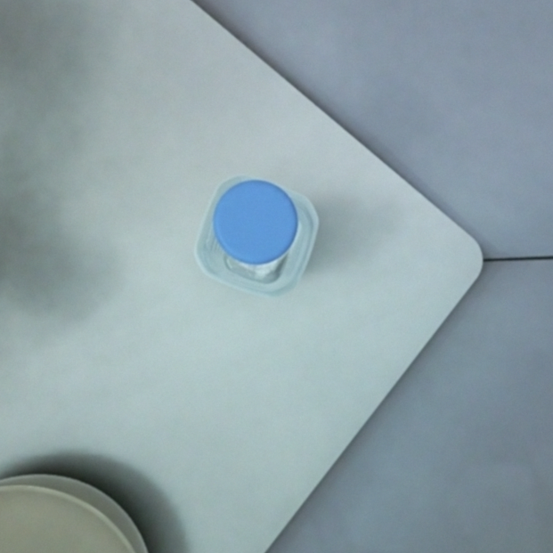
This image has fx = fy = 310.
Depth of point <158, 439> from the viewer?
A) 0.664 m
B) 1.021 m
C) 0.432 m
D) 0.281 m
D
Tell me the distance from the viewpoint to point <527, 507>.
A) 0.266 m
B) 0.152 m
C) 0.086 m
D) 0.467 m
B
How far is point <9, 16> from point <105, 47>?
A) 0.140 m
B) 0.089 m
B
Depth to point <426, 410>, please.
A) 0.393 m
B) 0.244 m
C) 0.151 m
D) 0.634 m
B
is point <174, 124> closer than 0.2 m to the camera
A) Yes
B) No
B
distance point <158, 439> and point <174, 124>
A) 0.285 m
B) 0.403 m
A
